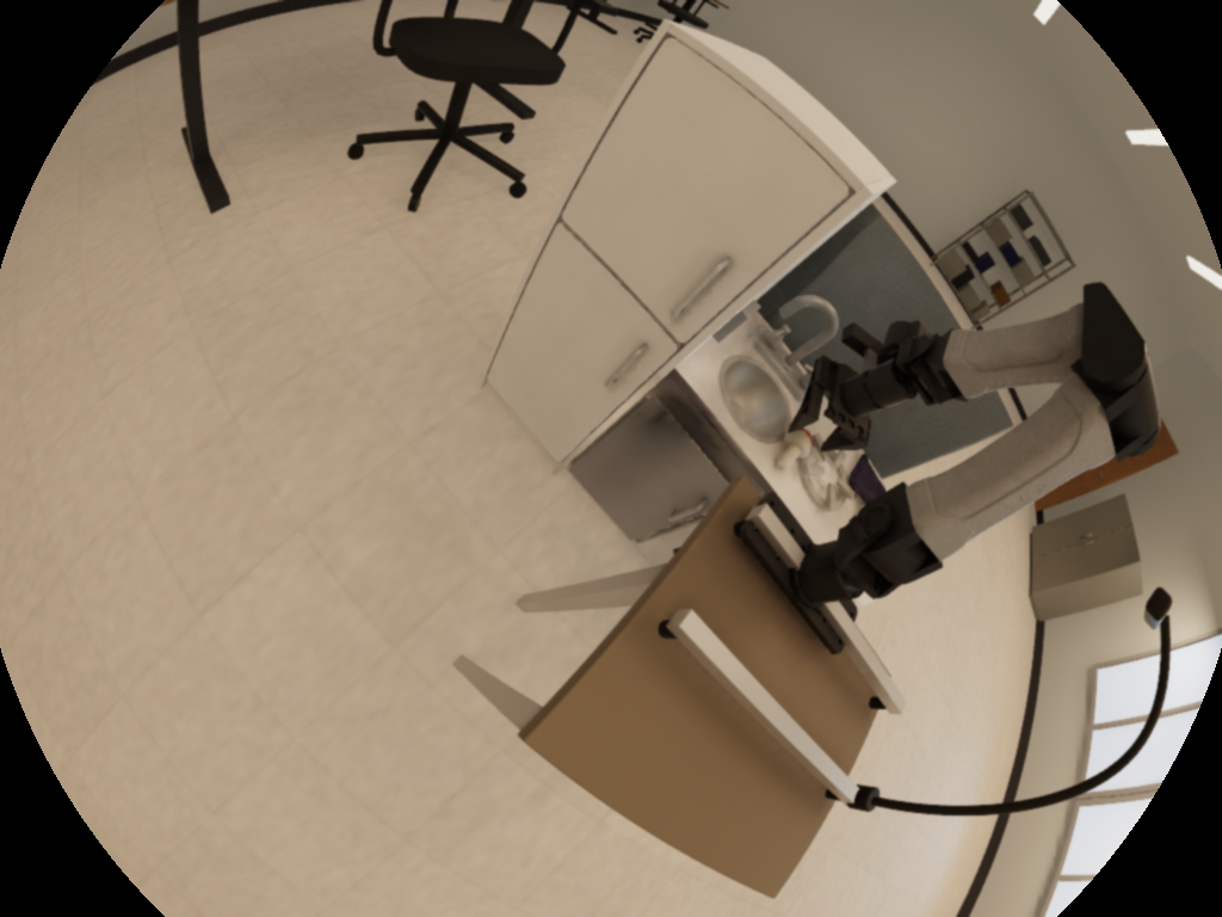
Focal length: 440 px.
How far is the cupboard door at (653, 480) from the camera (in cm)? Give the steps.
Real size ≈ 20.9 cm
Edge pixels: (611, 432), (687, 519)
Size in pixels = √((687 − 611)² + (519 − 432)²) = 116 px
Depth = focal length × real size / size in pixels = 440 × 20.9 / 116 = 79.3 cm
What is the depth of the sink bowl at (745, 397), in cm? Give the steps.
Real size ≈ 16.2 cm
Edge pixels: (727, 358), (782, 440)
Size in pixels = √((782 − 727)² + (440 − 358)²) = 99 px
Depth = focal length × real size / size in pixels = 440 × 16.2 / 99 = 72.0 cm
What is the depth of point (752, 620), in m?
0.422
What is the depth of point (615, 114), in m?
0.416
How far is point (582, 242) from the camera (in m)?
0.578
